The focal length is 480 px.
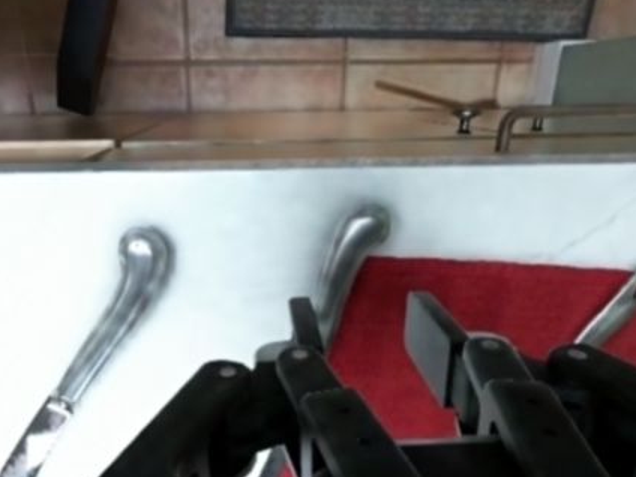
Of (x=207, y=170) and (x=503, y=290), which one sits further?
(x=503, y=290)

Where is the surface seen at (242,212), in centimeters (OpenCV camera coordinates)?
(-4.0, -1.3, 24.6)

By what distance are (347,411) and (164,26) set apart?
1.111 metres

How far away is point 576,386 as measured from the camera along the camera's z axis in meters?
0.117

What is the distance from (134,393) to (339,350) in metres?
0.122

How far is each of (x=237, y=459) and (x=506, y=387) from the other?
0.207ft

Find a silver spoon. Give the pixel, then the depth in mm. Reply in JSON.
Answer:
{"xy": [603, 321], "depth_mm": 290}

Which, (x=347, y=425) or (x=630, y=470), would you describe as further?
(x=630, y=470)

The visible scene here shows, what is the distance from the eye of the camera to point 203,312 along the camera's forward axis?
25.8 centimetres

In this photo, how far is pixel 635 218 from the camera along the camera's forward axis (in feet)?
0.927

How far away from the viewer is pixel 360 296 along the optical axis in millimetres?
267

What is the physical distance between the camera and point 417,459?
3.54 inches

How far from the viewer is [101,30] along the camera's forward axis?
889mm

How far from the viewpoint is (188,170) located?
0.774ft

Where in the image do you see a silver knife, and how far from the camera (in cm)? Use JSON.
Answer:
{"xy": [339, 251], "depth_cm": 24.3}

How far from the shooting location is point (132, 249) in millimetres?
227

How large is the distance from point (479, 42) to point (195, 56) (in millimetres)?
632

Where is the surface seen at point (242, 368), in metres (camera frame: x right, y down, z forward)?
(-0.019, 0.031, 0.113)
